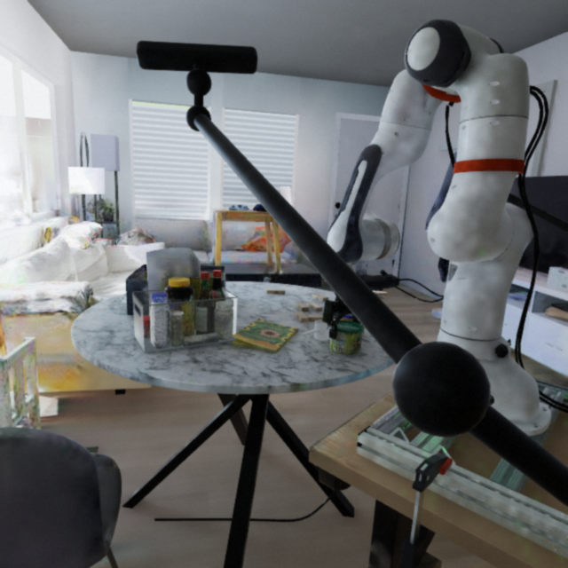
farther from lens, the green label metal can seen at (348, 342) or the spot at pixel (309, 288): spot at pixel (309, 288)
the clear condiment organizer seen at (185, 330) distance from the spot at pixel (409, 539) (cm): 69
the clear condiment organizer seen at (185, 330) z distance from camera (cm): 108
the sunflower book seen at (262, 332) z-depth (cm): 119
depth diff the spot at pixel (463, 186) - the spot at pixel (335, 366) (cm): -29
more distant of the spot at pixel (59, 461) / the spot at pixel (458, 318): spot at pixel (458, 318)
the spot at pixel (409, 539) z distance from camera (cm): 61
